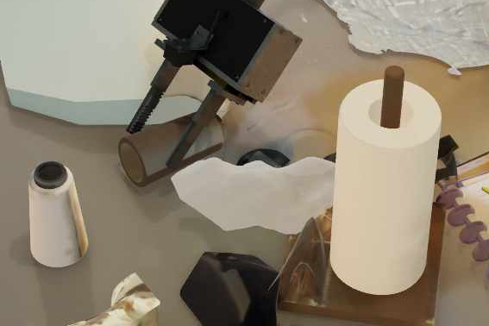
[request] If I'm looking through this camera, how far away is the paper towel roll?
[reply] about 1.25 metres
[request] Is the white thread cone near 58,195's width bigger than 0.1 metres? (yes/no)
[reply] no
